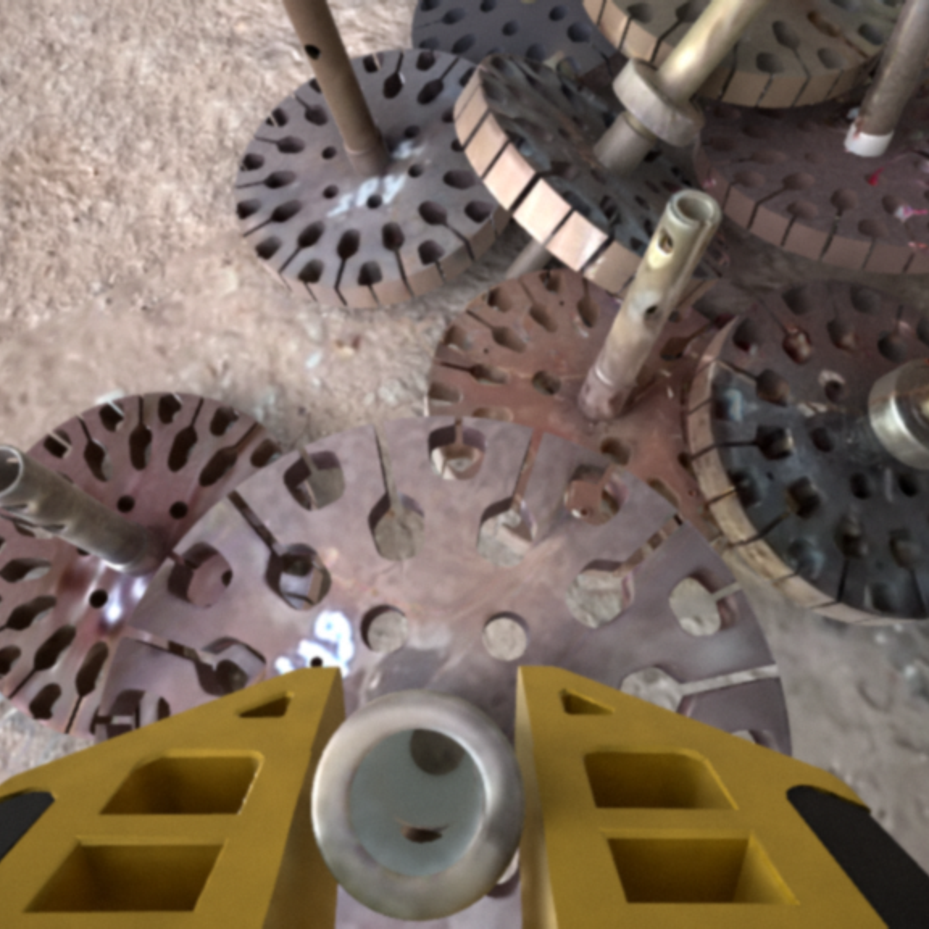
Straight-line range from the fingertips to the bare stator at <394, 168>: 317 millimeters.
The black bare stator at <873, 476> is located 263 millimeters from the end effector's fingertips.
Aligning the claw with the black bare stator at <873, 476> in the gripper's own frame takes 161 millimeters to the right and 85 millimeters down.
